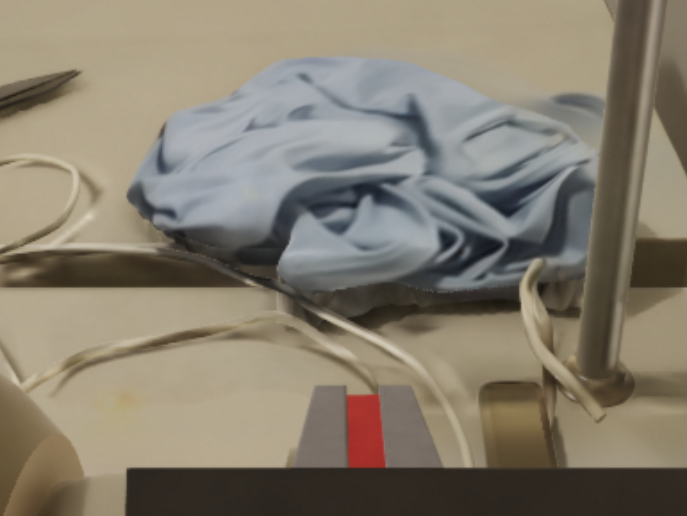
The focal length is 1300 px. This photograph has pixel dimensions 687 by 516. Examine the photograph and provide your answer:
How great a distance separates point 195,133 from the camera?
673 millimetres

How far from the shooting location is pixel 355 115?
657mm

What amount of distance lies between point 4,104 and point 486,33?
0.305 m

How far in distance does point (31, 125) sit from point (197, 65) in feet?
0.380

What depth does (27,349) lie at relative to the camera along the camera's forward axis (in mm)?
563

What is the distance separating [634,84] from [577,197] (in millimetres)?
117

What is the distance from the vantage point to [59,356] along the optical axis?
1.834 feet

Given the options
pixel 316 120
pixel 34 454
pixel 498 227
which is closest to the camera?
pixel 34 454

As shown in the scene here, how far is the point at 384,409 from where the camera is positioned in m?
0.178

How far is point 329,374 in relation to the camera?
1.799 feet

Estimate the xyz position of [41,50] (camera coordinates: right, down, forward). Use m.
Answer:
(-0.190, -0.130, 0.818)

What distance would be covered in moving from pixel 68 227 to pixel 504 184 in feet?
0.710

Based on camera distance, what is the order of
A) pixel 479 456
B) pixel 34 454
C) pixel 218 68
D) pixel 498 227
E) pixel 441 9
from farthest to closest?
pixel 441 9, pixel 218 68, pixel 498 227, pixel 479 456, pixel 34 454

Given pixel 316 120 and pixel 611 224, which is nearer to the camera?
pixel 611 224

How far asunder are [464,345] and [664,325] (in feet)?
0.294

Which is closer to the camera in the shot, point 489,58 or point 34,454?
point 34,454

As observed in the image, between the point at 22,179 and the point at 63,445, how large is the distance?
0.481 m

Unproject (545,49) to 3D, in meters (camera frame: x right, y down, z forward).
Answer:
(0.126, -0.131, 0.815)

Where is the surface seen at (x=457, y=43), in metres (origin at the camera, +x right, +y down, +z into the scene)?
(0.072, -0.135, 0.822)

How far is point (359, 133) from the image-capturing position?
25.03 inches

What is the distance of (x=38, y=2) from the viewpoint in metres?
0.880

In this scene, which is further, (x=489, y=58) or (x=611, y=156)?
(x=489, y=58)

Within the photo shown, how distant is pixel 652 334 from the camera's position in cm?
56.9
